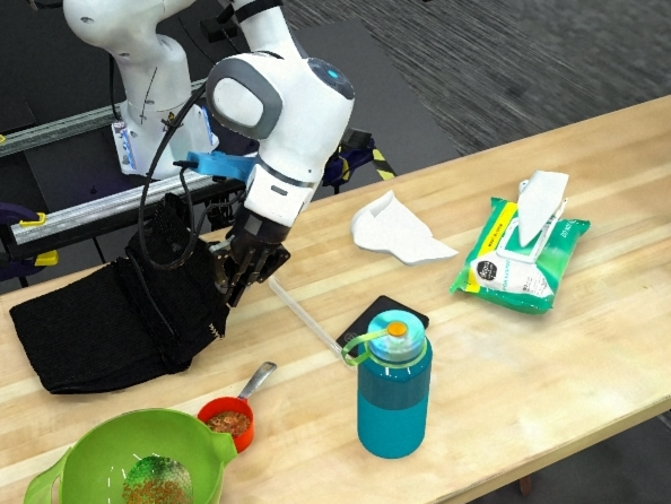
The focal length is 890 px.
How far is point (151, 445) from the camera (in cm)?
113.7
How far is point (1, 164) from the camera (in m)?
1.669
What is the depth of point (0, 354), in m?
1.274
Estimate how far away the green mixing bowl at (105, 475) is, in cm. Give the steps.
Actual size ≈ 19.9 cm
Edge pixels: (56, 462), (218, 502)
Size in the image = √((218 − 56)² + (502 − 462)²) = 167 px
Depth = focal length × actual size ÷ size in the image = 890 × 19.9 ÷ 167 = 106.1 cm
